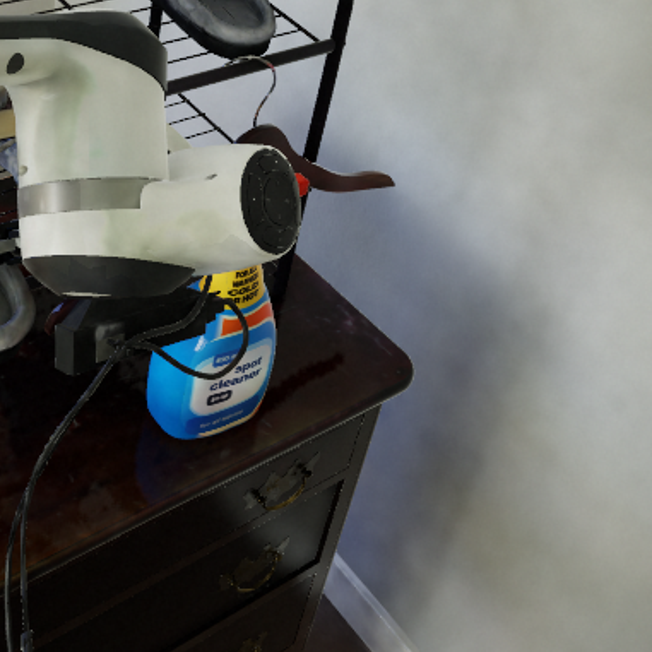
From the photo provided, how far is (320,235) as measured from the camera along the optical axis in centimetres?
176.8

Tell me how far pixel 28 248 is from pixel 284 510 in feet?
2.10

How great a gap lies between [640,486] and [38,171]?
93.7 centimetres

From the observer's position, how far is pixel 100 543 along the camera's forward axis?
1.07 meters

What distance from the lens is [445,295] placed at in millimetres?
1600

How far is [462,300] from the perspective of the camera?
5.176 feet

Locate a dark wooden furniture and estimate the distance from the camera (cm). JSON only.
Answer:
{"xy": [106, 570], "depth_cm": 113.7}

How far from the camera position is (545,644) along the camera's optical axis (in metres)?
1.67

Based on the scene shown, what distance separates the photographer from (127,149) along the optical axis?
2.387 ft

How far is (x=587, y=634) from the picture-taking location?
1.60m

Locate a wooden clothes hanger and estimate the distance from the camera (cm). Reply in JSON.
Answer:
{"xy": [356, 180], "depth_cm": 126.4}

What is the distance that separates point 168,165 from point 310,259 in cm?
100.9

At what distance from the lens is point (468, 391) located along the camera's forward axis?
5.338 feet

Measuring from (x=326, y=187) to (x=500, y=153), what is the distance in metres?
0.30

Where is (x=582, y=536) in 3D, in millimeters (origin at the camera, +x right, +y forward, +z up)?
(312, 1549, -254)

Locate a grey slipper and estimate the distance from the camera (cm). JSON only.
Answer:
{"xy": [213, 2], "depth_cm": 110.8}

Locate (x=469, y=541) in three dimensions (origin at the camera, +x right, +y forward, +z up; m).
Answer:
(0.195, 1.726, -0.292)

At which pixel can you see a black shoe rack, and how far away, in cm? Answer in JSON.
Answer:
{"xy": [322, 100], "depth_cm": 117.2}
